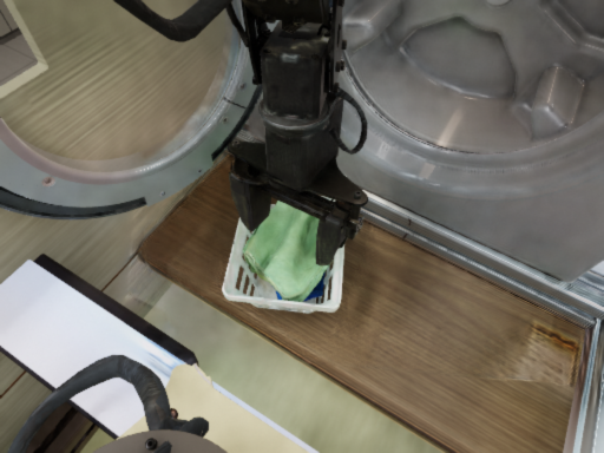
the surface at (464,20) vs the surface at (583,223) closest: surface at (583,223)
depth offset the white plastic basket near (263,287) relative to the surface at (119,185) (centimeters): 10.2
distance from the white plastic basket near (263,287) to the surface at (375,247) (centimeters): 13.0
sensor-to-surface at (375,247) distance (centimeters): 44.0
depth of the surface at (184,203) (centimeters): 46.0
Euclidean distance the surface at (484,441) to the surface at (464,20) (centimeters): 37.6
